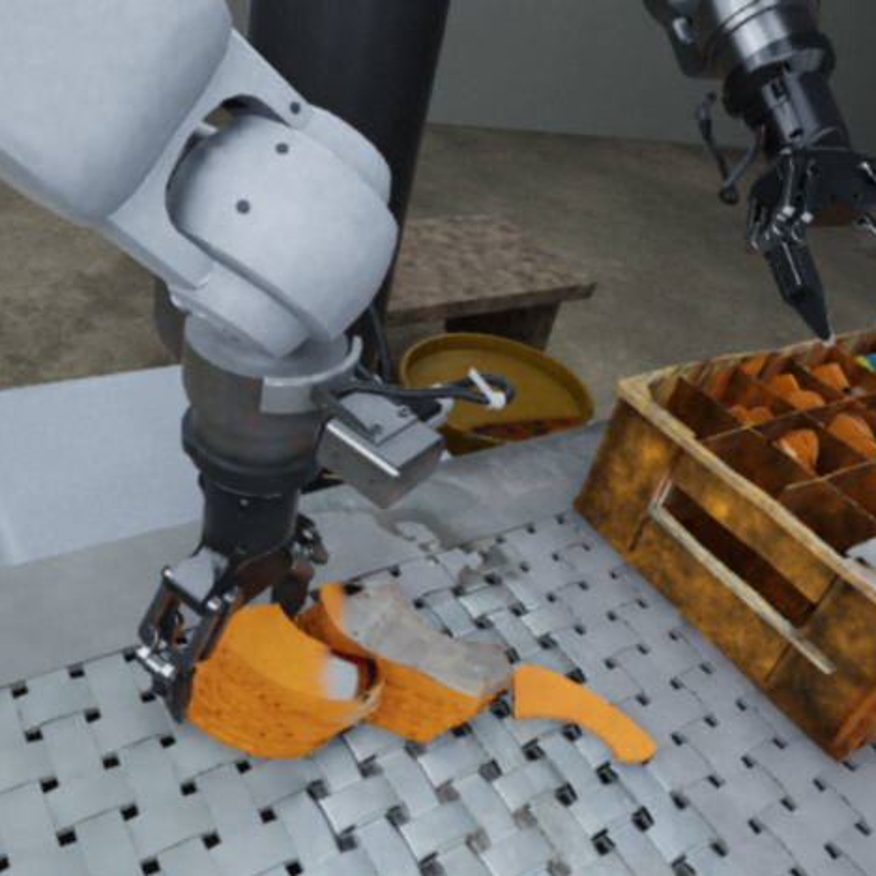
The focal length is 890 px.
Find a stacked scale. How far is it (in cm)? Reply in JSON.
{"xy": [405, 635], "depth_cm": 55.6}
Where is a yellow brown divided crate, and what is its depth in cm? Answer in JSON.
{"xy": [875, 650], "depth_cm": 55.8}
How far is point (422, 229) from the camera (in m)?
1.554
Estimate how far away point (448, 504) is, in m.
0.736
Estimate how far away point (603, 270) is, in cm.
214.2
